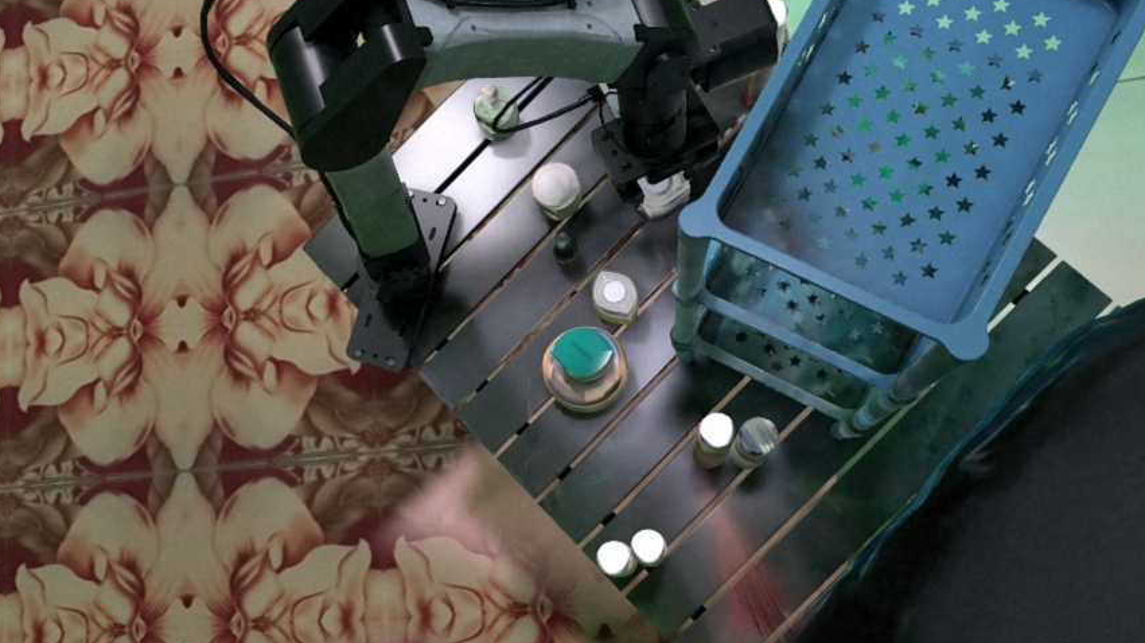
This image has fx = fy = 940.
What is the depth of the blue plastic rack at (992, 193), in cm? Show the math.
True size ≈ 18.7 cm
Opposite edges: (767, 81), (1042, 217)
Size in pixels = √((1042 - 767)² + (217 - 81)²) = 307 px
Depth = focal length · true size / size in pixels = 940 · 18.7 / 307 = 57.3 cm
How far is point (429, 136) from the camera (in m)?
1.06
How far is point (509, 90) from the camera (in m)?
1.00
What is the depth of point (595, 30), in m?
0.65
